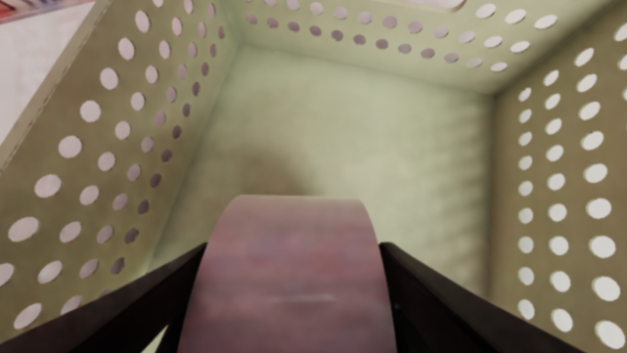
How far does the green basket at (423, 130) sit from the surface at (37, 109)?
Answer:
7.3 inches.
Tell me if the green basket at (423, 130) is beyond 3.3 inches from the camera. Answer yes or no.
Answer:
Yes.
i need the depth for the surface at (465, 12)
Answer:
5.0 inches.
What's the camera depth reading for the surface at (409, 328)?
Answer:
2.5 inches.
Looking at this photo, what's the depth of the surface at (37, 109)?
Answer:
2.9 inches.
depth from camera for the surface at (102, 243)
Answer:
4.1 inches.
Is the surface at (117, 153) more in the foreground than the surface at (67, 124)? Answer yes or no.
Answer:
No.
